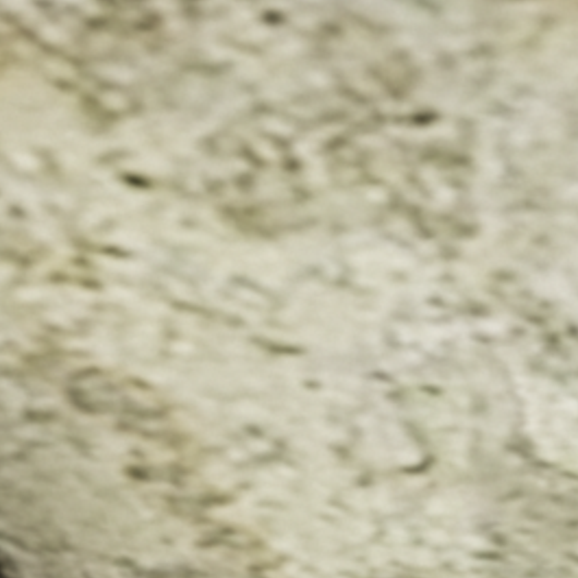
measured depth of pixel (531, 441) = 742 mm
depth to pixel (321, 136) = 629 mm
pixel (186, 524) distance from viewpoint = 807 mm
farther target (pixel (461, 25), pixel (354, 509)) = pixel (354, 509)
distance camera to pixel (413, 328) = 697 mm
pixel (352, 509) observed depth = 787 mm
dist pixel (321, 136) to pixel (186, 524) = 209 mm
